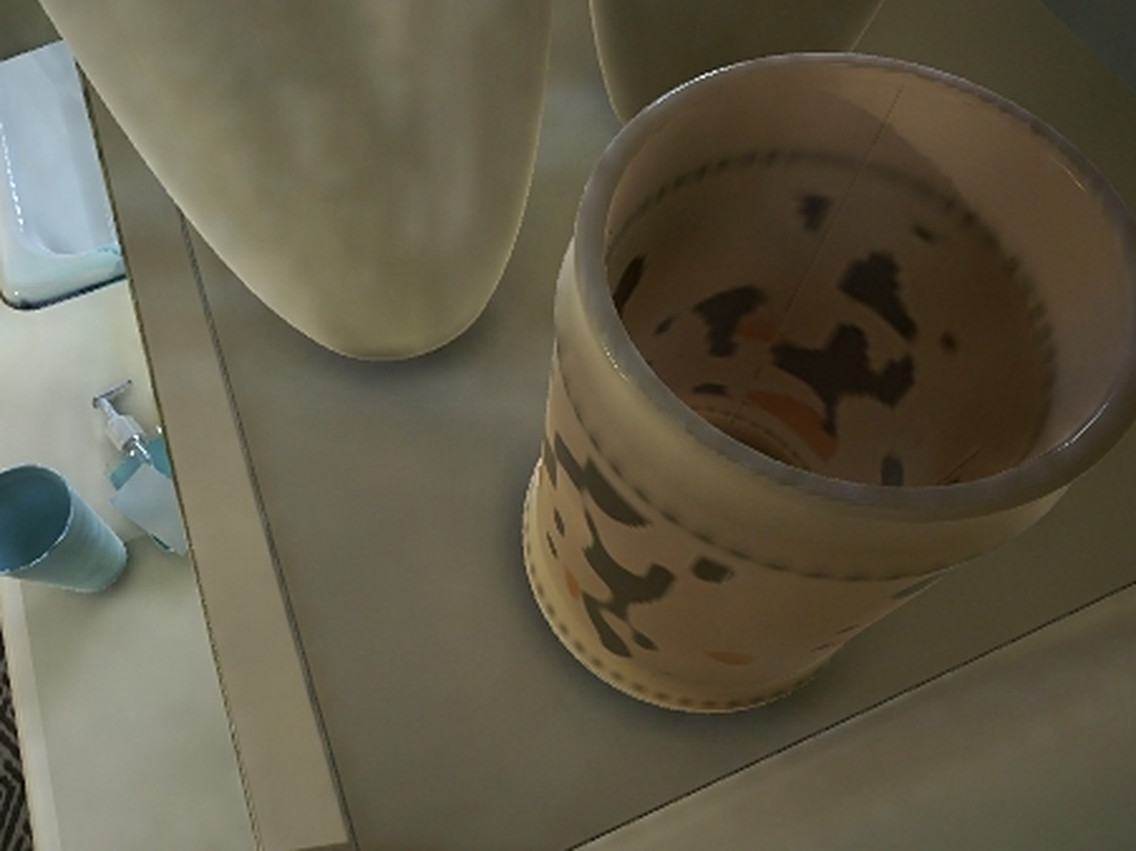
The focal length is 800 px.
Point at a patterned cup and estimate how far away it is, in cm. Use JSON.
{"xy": [724, 361], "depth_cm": 18.5}
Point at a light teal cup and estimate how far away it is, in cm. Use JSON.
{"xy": [46, 514], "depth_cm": 69.4}
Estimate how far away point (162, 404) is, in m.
0.224
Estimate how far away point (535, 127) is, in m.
0.171
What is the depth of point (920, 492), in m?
0.085
